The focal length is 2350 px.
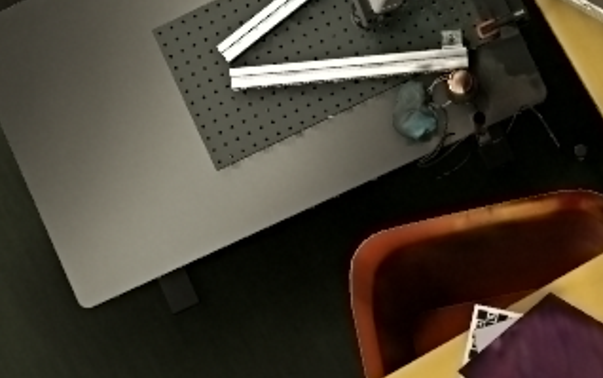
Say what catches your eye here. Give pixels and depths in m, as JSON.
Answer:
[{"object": "dark purple square", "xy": [567, 371], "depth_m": 4.488}]

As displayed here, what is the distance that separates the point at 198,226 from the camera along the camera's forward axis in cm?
457.6

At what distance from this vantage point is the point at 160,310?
17.481ft

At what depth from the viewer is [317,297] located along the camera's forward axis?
17.395ft

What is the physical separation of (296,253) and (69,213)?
0.846 m

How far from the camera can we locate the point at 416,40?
14.961 ft

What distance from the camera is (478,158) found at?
5304 millimetres

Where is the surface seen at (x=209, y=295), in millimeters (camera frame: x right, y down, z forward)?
(-208, 240, 5323)

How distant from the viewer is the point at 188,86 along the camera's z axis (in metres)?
4.592

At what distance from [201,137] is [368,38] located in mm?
376

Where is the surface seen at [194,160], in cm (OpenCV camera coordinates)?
(-20.9, -5.5, 459.0)

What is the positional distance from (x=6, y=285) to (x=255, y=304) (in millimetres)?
571

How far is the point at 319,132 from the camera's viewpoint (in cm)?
457.3

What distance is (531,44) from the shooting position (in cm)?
532.1
